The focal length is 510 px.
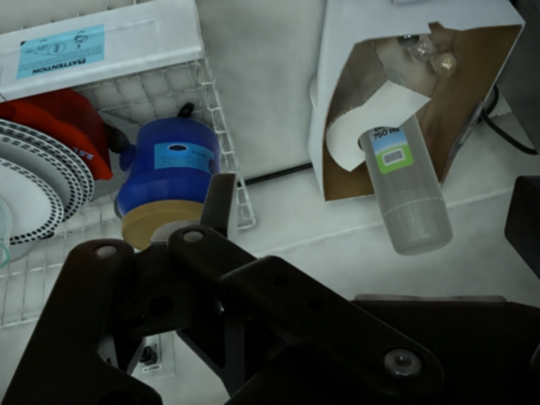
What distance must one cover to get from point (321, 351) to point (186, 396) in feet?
2.566

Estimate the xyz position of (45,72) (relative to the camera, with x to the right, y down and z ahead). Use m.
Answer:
(-0.235, -0.137, 0.533)

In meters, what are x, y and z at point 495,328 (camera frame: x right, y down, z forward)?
(0.040, 0.023, 0.092)

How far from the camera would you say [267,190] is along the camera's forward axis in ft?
3.116

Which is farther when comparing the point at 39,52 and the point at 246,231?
the point at 246,231

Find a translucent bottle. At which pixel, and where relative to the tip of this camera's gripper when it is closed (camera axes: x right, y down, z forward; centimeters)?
[409, 165], offset (16.4, -4.6, 55.0)

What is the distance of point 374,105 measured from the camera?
689 millimetres

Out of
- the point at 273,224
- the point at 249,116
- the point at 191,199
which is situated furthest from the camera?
the point at 273,224

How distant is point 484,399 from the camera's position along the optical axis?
77 mm

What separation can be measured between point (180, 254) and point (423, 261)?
775 millimetres

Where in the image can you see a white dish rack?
(22,67)

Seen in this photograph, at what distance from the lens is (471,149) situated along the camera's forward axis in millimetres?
905

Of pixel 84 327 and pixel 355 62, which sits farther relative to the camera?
pixel 355 62

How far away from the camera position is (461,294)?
0.792 m

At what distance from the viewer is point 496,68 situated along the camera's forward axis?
657 mm

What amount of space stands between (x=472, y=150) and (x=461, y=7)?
347mm

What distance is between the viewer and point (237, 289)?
94 mm

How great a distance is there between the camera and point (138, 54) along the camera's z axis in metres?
0.532

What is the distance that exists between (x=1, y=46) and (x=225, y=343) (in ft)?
1.914

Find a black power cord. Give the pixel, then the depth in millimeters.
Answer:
[516, 143], 752 millimeters
